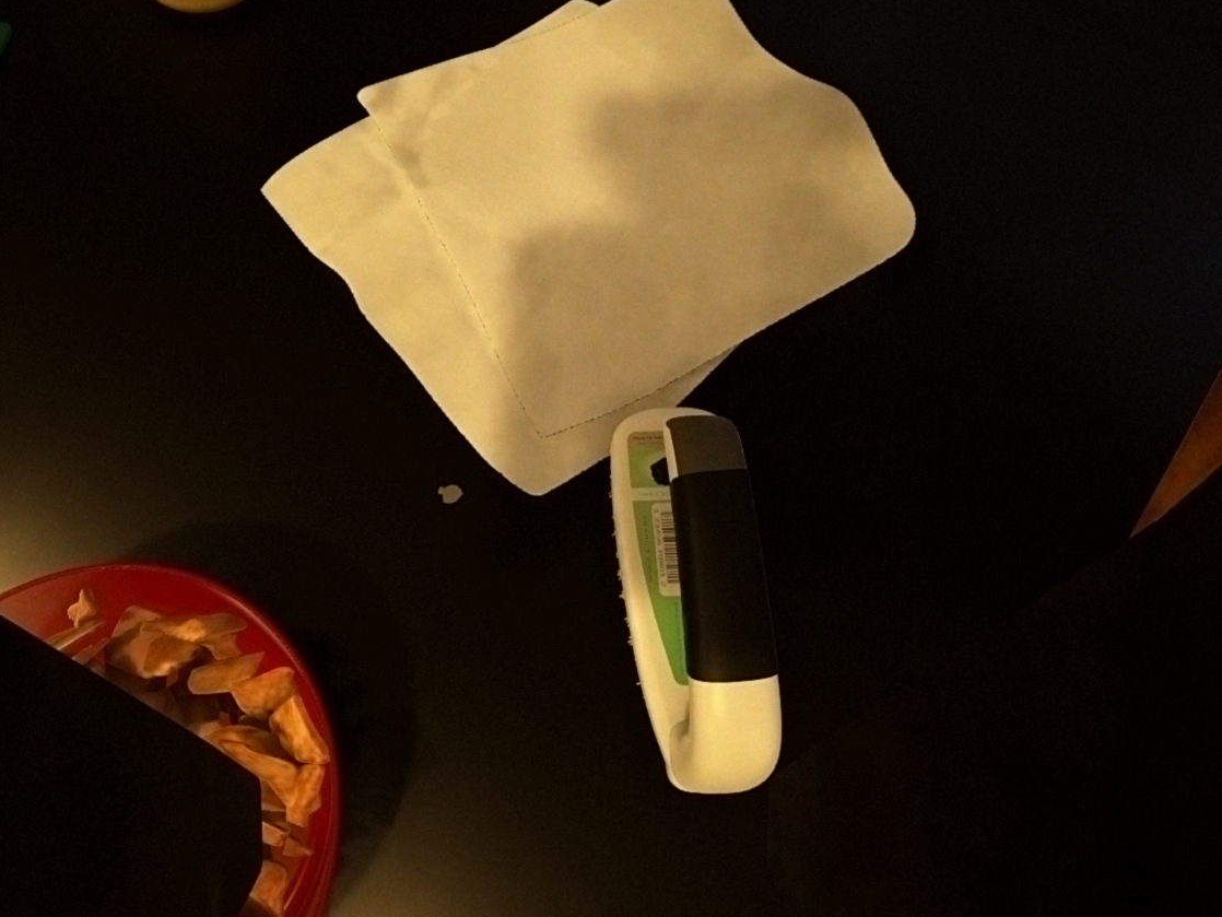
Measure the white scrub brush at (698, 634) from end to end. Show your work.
Actual size: about 10.4 cm
Endpoints: (666, 407), (722, 793)
Size in pixels = sqrt((722 - 666)^2 + (793 - 407)^2) = 390 px
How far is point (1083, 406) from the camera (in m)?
0.249
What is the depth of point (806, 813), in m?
0.075
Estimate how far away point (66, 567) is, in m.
0.229
